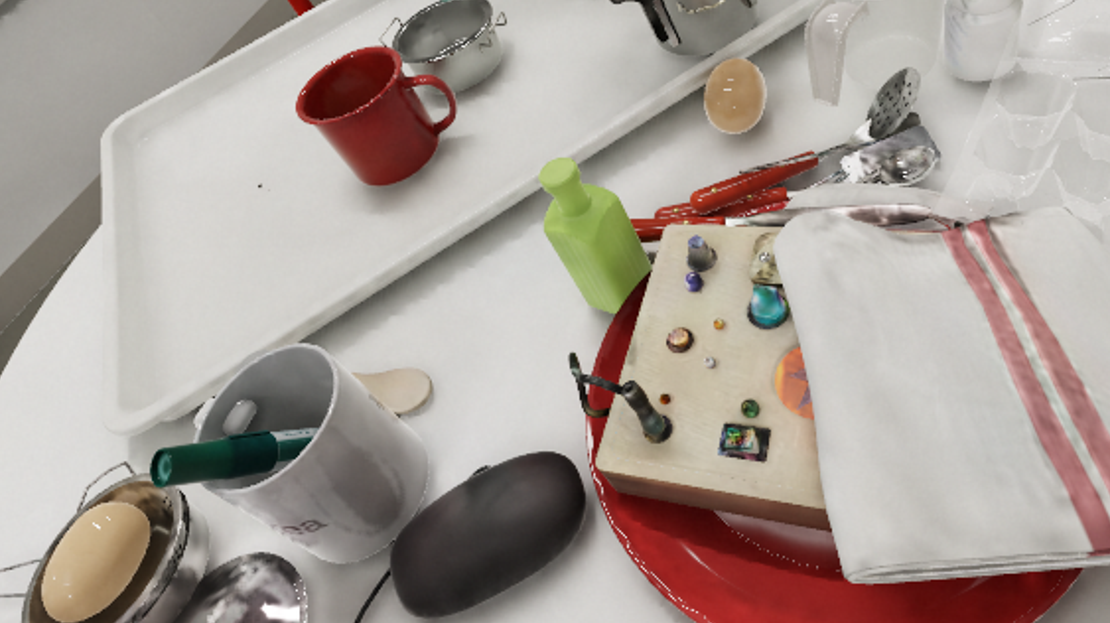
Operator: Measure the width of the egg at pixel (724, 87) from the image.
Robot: 4.4 centimetres
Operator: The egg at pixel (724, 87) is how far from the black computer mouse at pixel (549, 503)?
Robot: 29.5 centimetres
